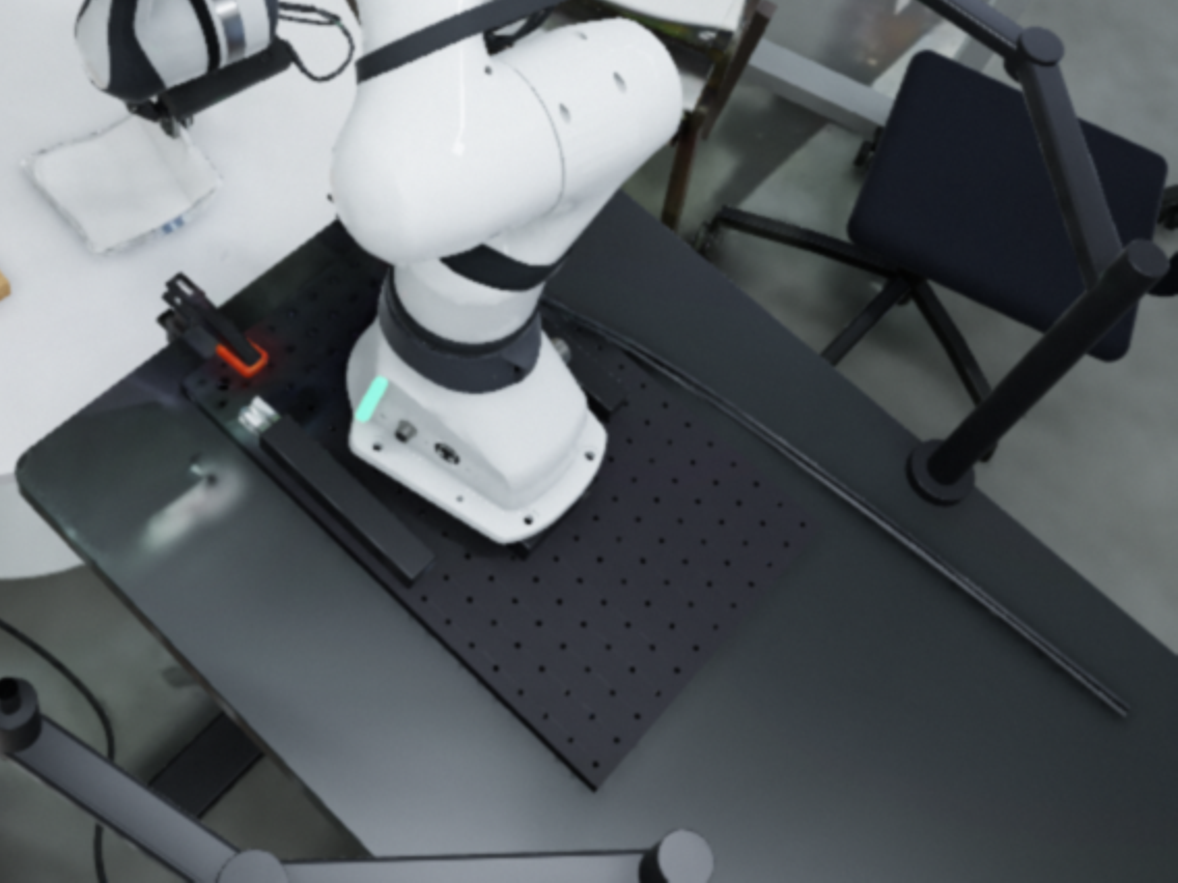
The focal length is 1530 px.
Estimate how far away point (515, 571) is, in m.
1.23
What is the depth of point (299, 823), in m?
2.05
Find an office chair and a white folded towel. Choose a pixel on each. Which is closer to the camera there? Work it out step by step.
Office chair: at (963, 125), depth ≈ 237.2 cm
White folded towel: at (104, 202), depth ≈ 163.9 cm
Compare the depths: 163.9 < 237.2
Closer: white folded towel
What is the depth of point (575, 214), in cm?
103.7
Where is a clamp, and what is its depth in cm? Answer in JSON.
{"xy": [183, 307], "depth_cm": 128.7}
